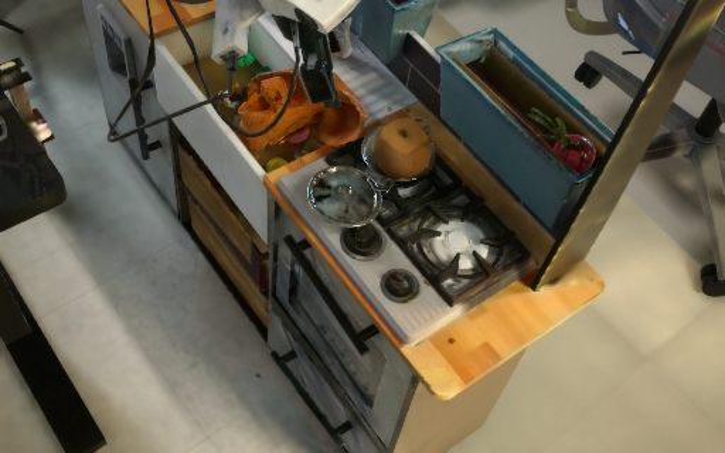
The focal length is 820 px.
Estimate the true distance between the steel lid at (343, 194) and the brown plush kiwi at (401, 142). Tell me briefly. Best guess: 0.10 metres.
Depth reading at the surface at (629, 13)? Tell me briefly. Depth: 1.58 metres.
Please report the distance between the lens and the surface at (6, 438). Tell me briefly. Approximately 1.46 metres.
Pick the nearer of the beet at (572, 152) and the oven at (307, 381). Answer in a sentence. The beet is closest.
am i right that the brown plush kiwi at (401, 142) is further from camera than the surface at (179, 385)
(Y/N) N
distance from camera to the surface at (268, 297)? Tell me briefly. About 1.43 metres.
